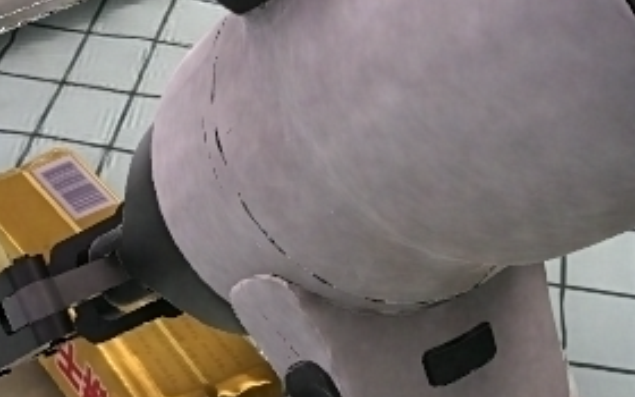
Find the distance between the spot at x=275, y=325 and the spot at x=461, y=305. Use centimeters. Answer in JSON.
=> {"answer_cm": 4.5}
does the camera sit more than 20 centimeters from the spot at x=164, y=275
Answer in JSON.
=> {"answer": true}
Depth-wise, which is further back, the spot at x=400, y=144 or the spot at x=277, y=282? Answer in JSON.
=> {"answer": "spot at x=277, y=282"}
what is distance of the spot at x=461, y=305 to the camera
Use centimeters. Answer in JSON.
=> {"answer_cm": 32.7}
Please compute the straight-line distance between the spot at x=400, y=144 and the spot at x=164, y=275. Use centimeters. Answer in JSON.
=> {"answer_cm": 14.6}
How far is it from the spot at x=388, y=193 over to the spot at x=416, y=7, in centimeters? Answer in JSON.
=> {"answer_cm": 4.3}
